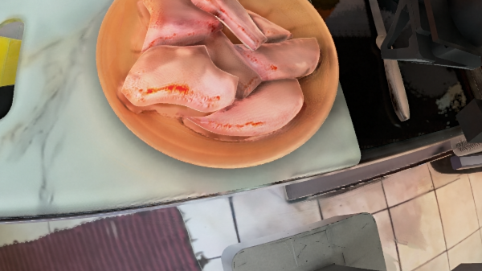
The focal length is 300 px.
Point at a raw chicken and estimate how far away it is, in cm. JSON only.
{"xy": [198, 84], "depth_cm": 19.3}
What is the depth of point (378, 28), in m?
0.329
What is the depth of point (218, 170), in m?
0.215
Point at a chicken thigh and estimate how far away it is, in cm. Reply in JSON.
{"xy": [176, 18], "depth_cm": 21.2}
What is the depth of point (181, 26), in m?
0.212
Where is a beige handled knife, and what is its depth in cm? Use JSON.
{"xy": [402, 104], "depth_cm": 28.9}
